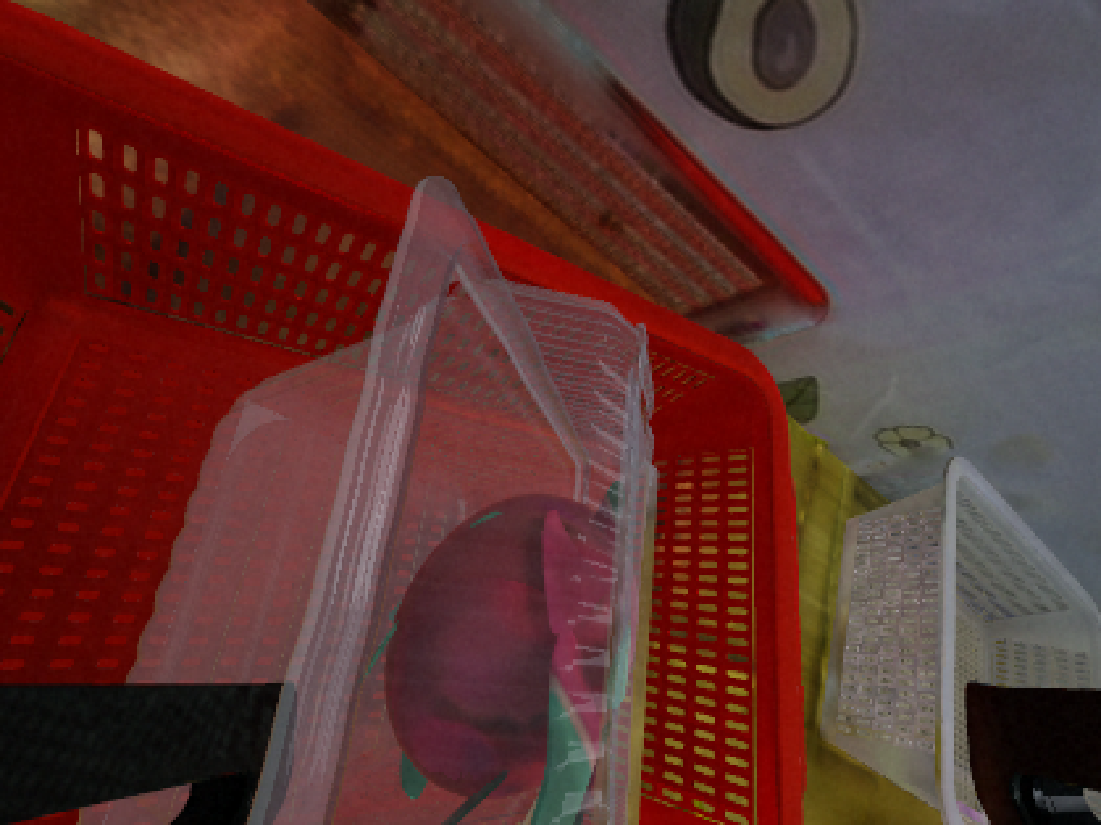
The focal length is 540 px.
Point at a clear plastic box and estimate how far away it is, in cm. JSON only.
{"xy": [516, 558], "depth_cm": 8.0}
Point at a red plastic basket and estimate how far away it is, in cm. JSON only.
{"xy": [45, 547], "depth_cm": 17.5}
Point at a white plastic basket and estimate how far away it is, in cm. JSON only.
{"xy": [921, 739], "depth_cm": 32.8}
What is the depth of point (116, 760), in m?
0.05
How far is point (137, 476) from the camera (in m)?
0.19
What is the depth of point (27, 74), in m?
0.13
